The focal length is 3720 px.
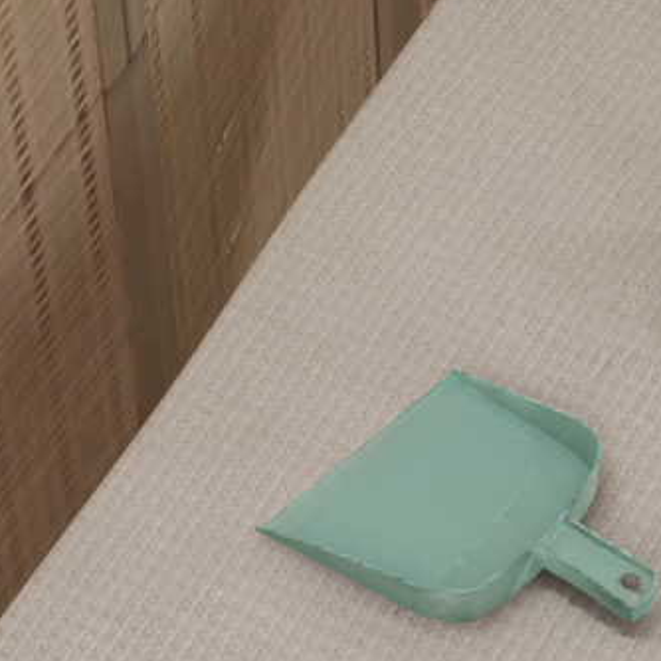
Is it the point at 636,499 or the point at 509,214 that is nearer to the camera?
the point at 636,499

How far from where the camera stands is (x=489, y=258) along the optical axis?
77.40 inches

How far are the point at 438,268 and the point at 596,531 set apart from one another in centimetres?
19.3

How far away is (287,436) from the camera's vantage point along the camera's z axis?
1891 mm

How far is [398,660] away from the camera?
1.796 metres

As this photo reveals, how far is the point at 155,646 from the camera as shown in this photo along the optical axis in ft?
5.926

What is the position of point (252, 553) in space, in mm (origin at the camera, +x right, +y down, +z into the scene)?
(-39, 110, 1842)

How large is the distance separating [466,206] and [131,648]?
0.334 meters

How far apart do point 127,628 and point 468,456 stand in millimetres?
197

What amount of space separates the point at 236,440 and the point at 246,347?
6.3 cm

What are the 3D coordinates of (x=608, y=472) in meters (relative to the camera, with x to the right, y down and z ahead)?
(0.139, 0.071, 1.868)

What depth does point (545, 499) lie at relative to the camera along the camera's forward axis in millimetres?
1855

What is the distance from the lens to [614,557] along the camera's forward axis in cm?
180.2

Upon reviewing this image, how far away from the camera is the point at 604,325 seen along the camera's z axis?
1.932 m

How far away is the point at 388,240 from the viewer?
197.7 centimetres
